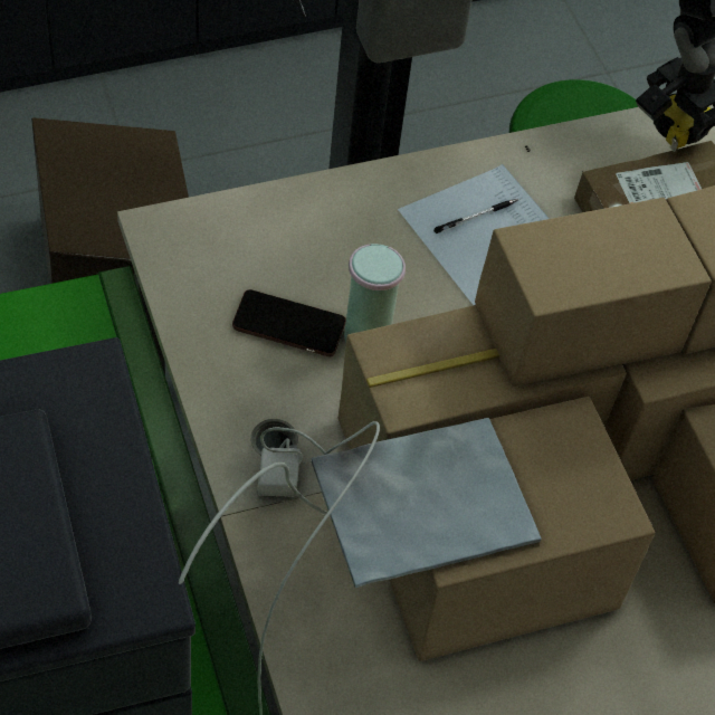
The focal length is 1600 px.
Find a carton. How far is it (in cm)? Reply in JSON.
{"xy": [532, 489], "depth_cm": 209.4}
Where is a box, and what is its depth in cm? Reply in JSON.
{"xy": [550, 296], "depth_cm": 206.7}
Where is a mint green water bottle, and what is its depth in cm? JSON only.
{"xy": [388, 267], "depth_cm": 233.6}
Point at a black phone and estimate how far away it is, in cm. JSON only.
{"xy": [260, 321], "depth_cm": 249.9}
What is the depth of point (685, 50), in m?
2.531
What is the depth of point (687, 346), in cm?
221.2
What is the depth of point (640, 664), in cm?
219.2
